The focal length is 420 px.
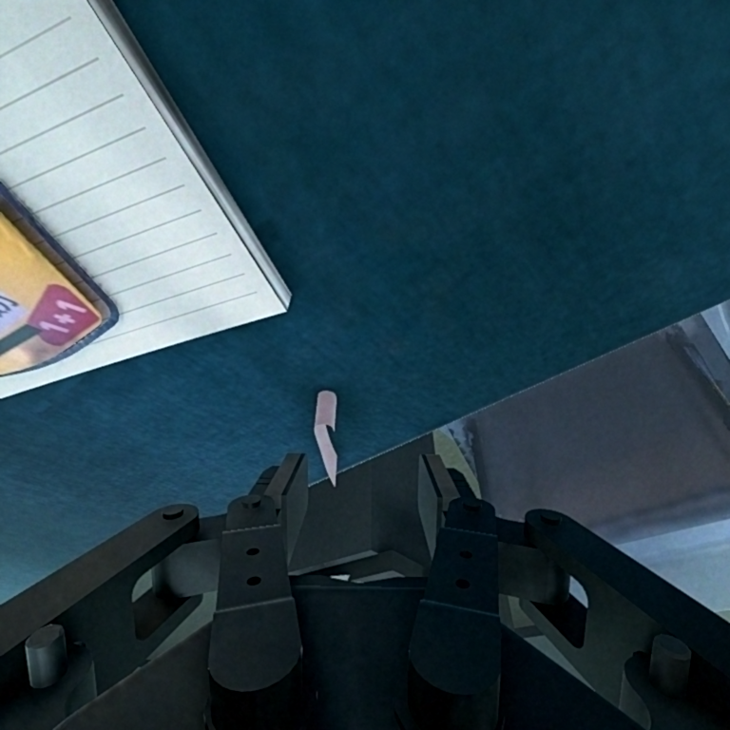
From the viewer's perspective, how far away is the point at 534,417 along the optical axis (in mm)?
389

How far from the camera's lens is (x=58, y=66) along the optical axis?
10.5 centimetres

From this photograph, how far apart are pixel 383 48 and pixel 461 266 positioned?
0.072 metres

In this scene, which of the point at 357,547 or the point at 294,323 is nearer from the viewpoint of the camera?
the point at 294,323

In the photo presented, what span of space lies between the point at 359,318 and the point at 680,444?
267 millimetres

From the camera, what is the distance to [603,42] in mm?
108

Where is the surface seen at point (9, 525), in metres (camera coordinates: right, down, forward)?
(-0.276, 0.125, 0.330)

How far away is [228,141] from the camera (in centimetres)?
12.6

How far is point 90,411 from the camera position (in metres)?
0.222

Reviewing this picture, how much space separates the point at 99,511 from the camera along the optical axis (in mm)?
311

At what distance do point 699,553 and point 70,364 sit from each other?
0.379 meters

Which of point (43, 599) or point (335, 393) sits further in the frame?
point (335, 393)

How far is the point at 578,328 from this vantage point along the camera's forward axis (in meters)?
0.177

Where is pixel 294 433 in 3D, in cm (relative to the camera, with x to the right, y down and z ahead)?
(-3.9, 3.8, 23.5)

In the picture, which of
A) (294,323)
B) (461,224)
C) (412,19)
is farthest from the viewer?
(294,323)

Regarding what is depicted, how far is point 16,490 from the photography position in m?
0.288

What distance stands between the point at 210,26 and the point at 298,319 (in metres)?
0.096
